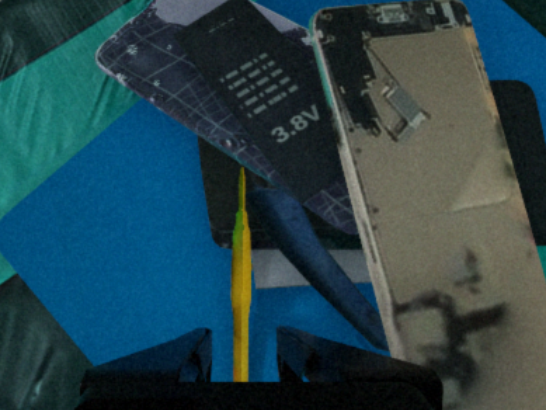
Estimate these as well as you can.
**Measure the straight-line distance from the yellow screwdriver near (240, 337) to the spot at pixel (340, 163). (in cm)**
About 9 cm.

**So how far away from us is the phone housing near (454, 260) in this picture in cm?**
About 16 cm.

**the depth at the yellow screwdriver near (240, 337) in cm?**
About 18 cm.

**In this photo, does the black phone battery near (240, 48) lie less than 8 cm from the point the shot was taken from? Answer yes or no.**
No.

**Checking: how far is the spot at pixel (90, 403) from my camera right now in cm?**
About 8 cm.

